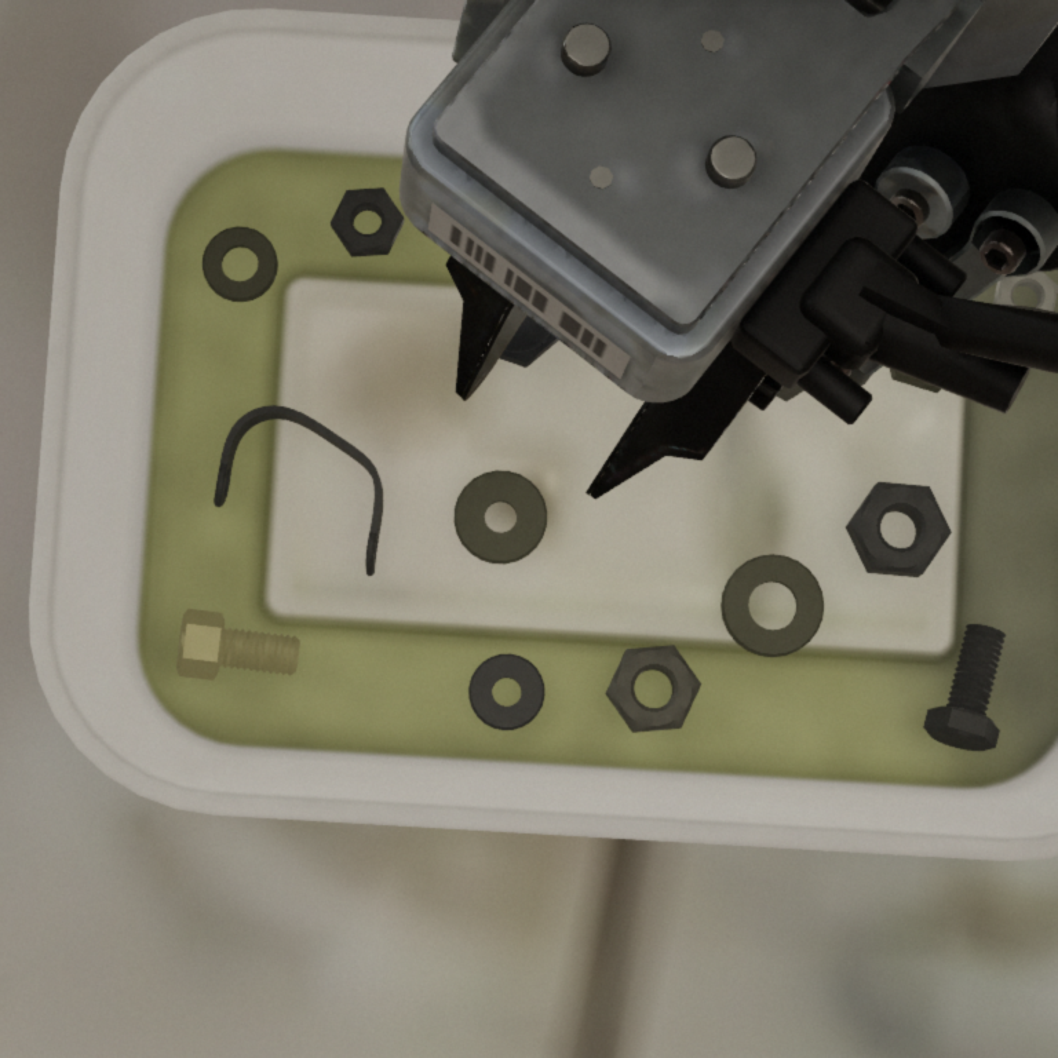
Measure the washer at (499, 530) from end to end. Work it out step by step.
True size: about 1.6 cm
Edge pixels: (496, 563), (505, 471)
Size in the image = sqrt((505 - 496)^2 + (563 - 471)^2) = 92 px
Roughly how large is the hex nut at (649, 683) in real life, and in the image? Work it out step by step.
True size: about 1.6 cm
Edge pixels: (626, 650), (680, 727)
Size in the image = sqrt((680 - 626)^2 + (727 - 650)^2) = 94 px
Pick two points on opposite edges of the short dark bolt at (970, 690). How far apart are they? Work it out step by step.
True size: about 2.1 cm
Edge pixels: (956, 747), (987, 625)
Size in the image = sqrt((987 - 956)^2 + (747 - 625)^2) = 126 px
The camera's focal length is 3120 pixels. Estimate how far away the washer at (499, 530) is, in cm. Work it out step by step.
Distance = focal length * true size / size in the image = 3120 * 1.6 / 92 = 54.3 cm
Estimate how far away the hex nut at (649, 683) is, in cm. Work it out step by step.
Distance = focal length * true size / size in the image = 3120 * 1.6 / 94 = 53.1 cm
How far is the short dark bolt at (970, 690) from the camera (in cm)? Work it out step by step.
Distance = focal length * true size / size in the image = 3120 * 2.1 / 126 = 52.0 cm
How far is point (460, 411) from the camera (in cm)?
53.5
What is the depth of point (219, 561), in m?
0.534
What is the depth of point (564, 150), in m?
0.338
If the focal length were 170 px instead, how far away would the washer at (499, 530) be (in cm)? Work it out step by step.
Distance = focal length * true size / size in the image = 170 * 1.6 / 92 = 3.0 cm
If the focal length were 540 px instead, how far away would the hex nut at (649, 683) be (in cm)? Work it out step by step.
Distance = focal length * true size / size in the image = 540 * 1.6 / 94 = 9.2 cm
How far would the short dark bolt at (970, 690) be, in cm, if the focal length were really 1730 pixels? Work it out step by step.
Distance = focal length * true size / size in the image = 1730 * 2.1 / 126 = 28.8 cm
